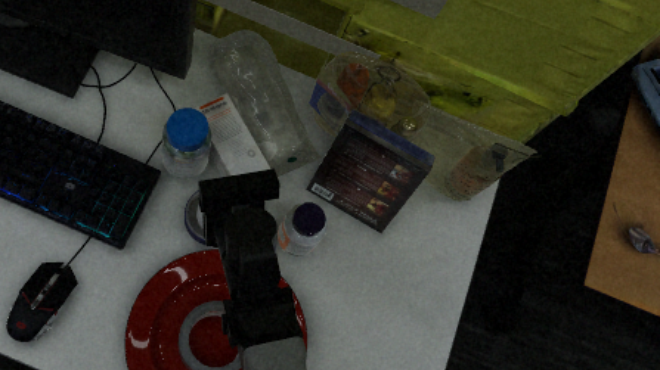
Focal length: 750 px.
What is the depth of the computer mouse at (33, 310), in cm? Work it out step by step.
Real size ≈ 12.2 cm
Edge pixels: (16, 340), (63, 263)
Size in pixels = √((63 - 16)² + (340 - 263)²) = 90 px
Depth = focal length · real size / size in pixels = 750 · 12.2 / 90 = 101.7 cm
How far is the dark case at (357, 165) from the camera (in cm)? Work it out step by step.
Real size ≈ 13.7 cm
Edge pixels: (329, 149), (410, 196)
Size in pixels = √((410 - 329)² + (196 - 149)²) = 94 px
Depth = focal length · real size / size in pixels = 750 · 13.7 / 94 = 109.3 cm
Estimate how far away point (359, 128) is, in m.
1.06
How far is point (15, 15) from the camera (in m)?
1.08
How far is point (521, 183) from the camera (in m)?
2.07
